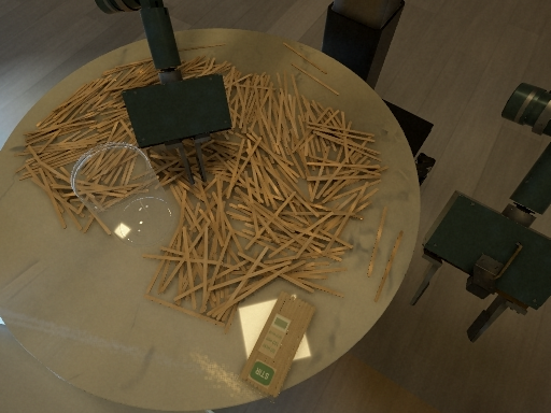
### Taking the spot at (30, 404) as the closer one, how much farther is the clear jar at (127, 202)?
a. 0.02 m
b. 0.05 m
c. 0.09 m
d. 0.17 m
c. 0.09 m

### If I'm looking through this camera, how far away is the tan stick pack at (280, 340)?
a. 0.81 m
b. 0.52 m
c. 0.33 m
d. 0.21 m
b. 0.52 m

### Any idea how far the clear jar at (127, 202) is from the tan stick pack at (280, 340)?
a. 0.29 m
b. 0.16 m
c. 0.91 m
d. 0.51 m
a. 0.29 m

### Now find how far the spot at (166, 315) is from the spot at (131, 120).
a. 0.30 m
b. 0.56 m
a. 0.30 m

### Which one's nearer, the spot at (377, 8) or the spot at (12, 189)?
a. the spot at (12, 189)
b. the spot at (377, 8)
a. the spot at (12, 189)

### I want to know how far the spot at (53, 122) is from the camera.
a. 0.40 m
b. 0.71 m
b. 0.71 m

